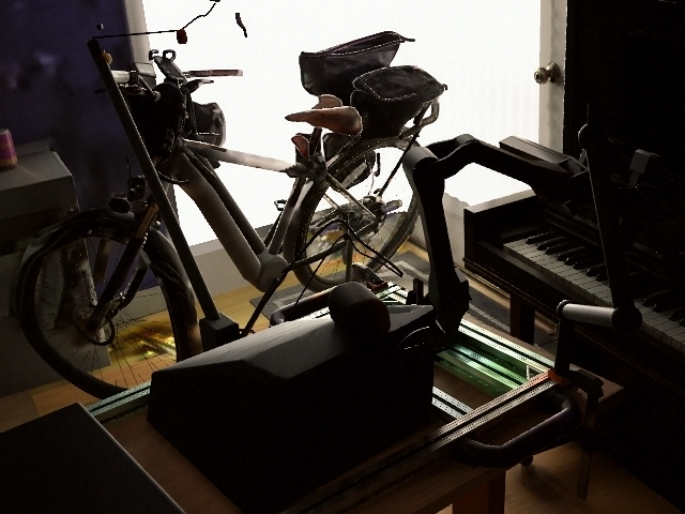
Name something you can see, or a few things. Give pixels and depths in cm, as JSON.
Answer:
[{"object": "bicycle", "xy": [374, 111], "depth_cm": 313.0}, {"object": "short dark cylinder", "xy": [362, 304], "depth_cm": 137.1}]

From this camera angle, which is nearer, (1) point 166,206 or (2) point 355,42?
(1) point 166,206

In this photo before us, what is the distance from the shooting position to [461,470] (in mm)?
1438

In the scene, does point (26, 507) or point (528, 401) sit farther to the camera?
point (528, 401)

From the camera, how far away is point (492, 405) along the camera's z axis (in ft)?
5.004

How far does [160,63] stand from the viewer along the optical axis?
8.739 feet

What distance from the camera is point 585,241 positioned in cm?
211.9

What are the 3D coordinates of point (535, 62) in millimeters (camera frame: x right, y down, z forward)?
(614, -617, 2975)

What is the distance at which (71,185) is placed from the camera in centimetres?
293.8

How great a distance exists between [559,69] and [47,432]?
2020mm

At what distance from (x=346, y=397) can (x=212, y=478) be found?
0.253m

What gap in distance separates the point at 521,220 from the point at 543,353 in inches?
23.58

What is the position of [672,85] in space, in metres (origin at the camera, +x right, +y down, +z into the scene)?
(0.704, -0.367, 1.997)

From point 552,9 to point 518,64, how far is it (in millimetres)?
251

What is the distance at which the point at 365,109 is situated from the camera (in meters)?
3.131

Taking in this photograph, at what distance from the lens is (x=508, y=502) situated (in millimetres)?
2483

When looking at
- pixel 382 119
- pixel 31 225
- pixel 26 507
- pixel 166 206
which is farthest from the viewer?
pixel 382 119

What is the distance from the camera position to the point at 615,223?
115.9 cm
